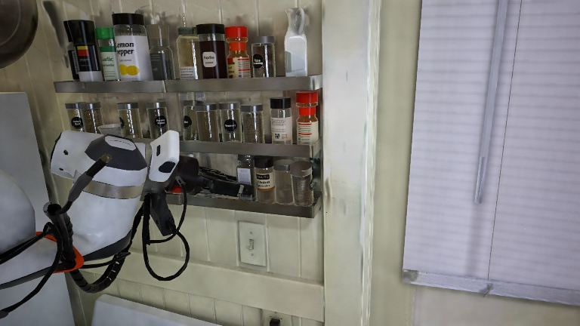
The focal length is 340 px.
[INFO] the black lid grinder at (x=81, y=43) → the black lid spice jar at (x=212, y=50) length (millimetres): 322
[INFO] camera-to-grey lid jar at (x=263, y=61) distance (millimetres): 641
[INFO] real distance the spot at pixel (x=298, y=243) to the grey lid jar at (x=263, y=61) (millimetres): 422
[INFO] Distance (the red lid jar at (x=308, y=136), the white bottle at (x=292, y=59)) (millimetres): 148
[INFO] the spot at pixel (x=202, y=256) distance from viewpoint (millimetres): 913
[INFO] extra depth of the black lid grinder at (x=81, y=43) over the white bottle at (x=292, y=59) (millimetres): 119
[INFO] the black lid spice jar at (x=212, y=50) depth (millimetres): 660
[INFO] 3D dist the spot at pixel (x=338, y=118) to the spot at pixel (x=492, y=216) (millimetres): 413
